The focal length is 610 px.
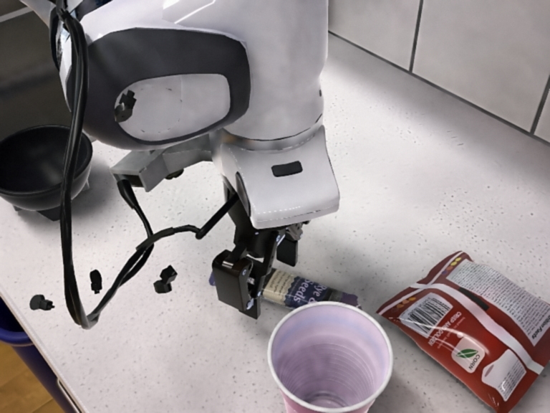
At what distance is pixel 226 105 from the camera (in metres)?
0.378

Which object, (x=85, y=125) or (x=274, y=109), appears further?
(x=274, y=109)

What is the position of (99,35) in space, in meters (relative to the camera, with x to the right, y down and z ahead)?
(-0.099, -0.097, 0.345)

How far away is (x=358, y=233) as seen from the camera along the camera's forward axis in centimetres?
69.0

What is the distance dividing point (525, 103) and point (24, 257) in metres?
0.636

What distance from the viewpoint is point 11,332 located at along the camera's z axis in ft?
3.361

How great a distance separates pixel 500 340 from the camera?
0.529 metres

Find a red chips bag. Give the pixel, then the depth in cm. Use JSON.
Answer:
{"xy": [490, 345], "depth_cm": 52.9}

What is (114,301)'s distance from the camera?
0.631 m

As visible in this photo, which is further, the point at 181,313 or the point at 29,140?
the point at 29,140

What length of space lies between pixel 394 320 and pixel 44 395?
1194mm

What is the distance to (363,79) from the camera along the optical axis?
35.68 inches

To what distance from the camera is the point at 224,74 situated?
36.2cm

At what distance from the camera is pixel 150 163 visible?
471mm

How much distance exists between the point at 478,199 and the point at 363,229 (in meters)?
0.148

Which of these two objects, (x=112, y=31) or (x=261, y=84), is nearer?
(x=112, y=31)

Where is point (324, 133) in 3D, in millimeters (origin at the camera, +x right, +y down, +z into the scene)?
(36, -54, 447)

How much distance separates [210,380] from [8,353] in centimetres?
120.7

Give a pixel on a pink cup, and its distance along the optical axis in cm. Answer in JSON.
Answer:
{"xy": [304, 366], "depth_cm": 51.8}
